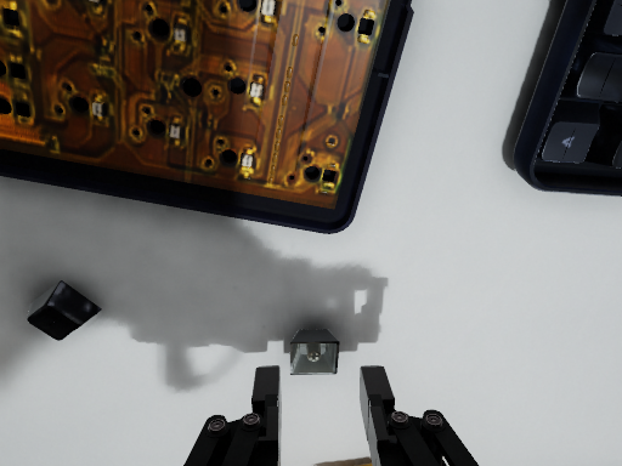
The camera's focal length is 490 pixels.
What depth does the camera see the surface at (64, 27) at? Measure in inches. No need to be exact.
4 in
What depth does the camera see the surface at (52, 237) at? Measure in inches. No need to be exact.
6 in
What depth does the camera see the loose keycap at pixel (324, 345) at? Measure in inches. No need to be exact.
8 in
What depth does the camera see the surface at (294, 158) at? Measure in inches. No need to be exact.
5 in
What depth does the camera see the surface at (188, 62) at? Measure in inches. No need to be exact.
5 in
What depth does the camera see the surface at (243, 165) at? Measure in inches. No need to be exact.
5 in
